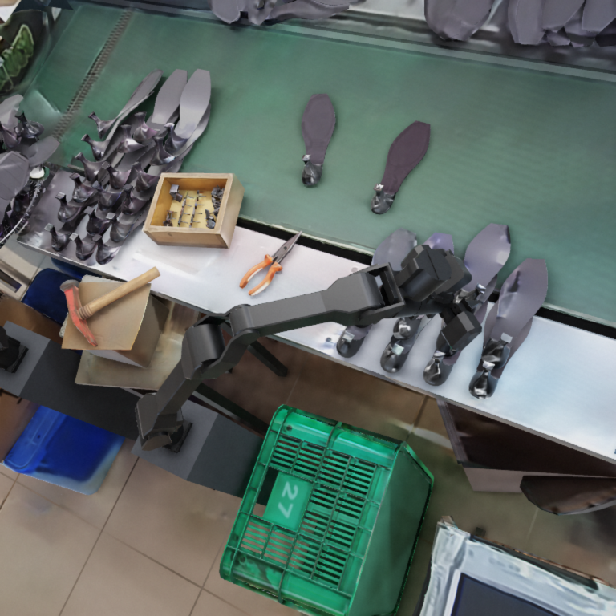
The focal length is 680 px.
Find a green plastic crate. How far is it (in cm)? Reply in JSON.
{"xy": [381, 577], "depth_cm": 158.7}
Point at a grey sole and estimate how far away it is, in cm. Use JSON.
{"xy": [106, 197], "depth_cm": 156.3}
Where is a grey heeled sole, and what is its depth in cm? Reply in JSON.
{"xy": [389, 360], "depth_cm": 123.3}
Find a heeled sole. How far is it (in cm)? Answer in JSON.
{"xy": [411, 151], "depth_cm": 143.6}
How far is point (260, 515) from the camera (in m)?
2.068
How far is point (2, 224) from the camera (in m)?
1.537
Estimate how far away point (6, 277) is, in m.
2.029
